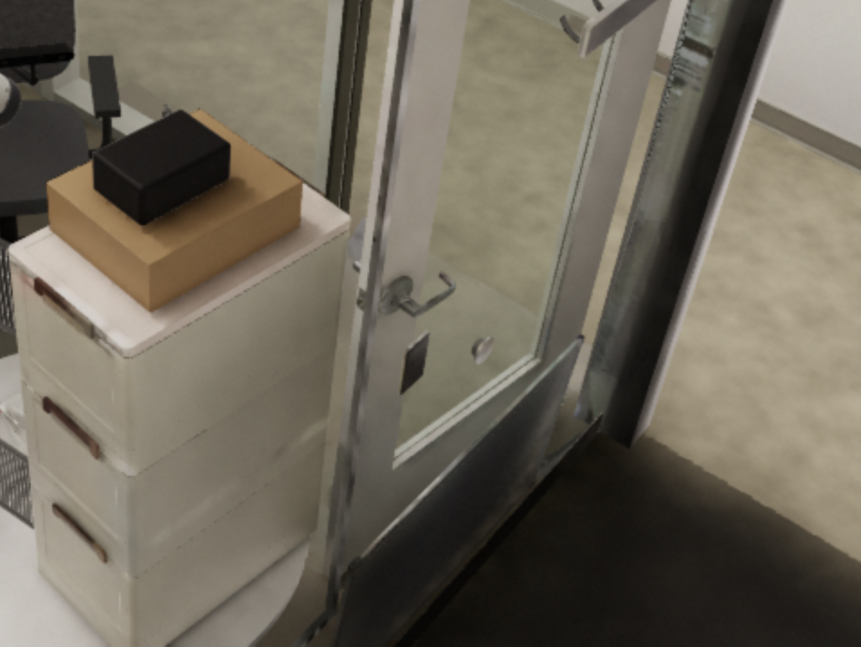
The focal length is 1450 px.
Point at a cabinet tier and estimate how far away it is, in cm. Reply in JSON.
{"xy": [231, 455], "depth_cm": 248.4}
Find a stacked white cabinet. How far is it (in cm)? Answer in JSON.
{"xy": [81, 568], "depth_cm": 259.6}
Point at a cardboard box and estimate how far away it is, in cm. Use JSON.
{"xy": [172, 262], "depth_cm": 214.3}
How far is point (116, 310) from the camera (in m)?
2.17
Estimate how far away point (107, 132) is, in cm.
414.5
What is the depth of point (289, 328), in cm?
241.5
